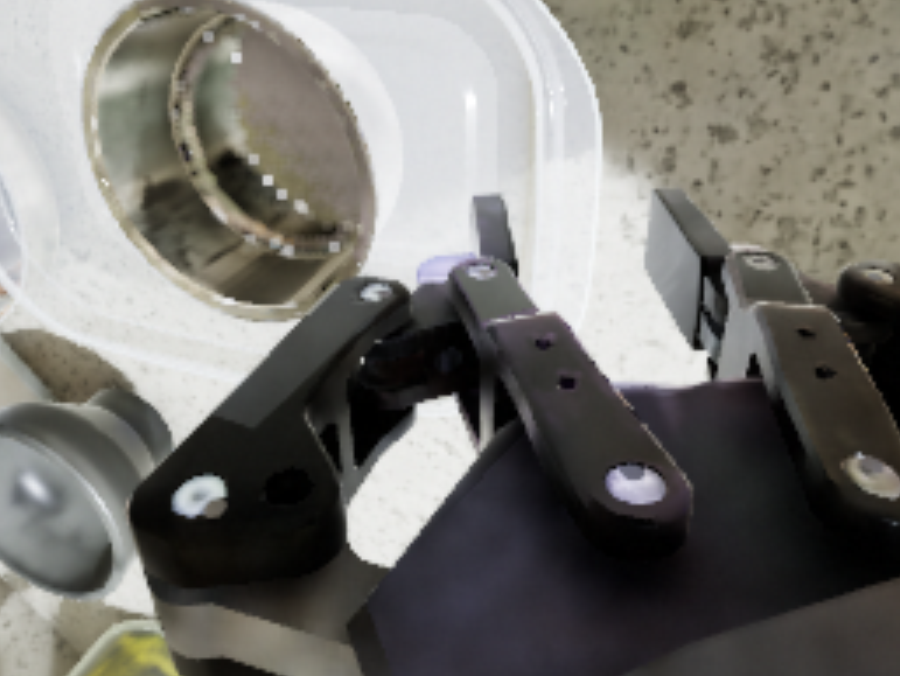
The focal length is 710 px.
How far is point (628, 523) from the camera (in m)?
0.070
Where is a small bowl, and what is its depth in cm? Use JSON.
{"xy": [15, 499], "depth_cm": 35.0}
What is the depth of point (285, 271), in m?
0.271
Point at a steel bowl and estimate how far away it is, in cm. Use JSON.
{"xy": [285, 166], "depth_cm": 27.1}
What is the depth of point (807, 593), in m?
0.070
